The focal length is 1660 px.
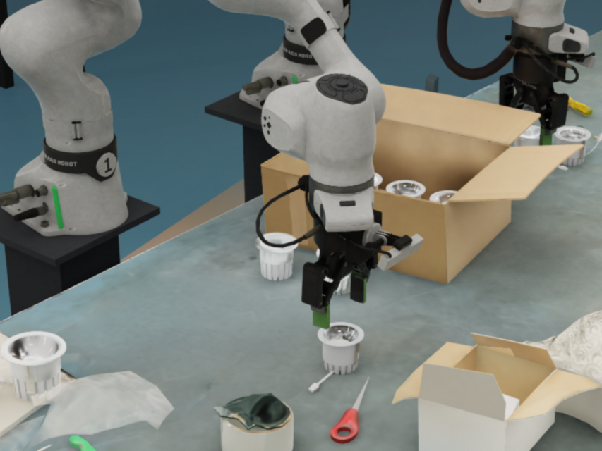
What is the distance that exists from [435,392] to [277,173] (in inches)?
25.07

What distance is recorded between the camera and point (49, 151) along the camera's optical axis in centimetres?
268.1

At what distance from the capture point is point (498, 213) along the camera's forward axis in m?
2.706

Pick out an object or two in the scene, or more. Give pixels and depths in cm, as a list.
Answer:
- small carton (459, 393): 209.4 cm
- translucent plastic bag (70, 411): 222.5 cm
- white led fixture (45, 355): 228.8 cm

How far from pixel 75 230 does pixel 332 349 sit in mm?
589

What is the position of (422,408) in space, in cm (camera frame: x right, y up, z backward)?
(15.6, -23.6, -213.7)

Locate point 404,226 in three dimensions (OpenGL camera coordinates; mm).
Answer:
(159, -2, -2561)

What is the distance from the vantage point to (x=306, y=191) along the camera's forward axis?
223.4cm

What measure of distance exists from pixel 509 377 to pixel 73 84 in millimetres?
843

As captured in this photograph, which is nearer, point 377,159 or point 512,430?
point 512,430

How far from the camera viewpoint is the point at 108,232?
8.918ft

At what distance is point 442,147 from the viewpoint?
2.773m

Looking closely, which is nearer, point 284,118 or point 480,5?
point 284,118

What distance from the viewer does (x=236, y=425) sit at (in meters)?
2.205

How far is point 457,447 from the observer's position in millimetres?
2131

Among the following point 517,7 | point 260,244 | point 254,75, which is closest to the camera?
point 260,244

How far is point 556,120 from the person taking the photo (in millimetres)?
2825

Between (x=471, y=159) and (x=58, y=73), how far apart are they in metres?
0.695
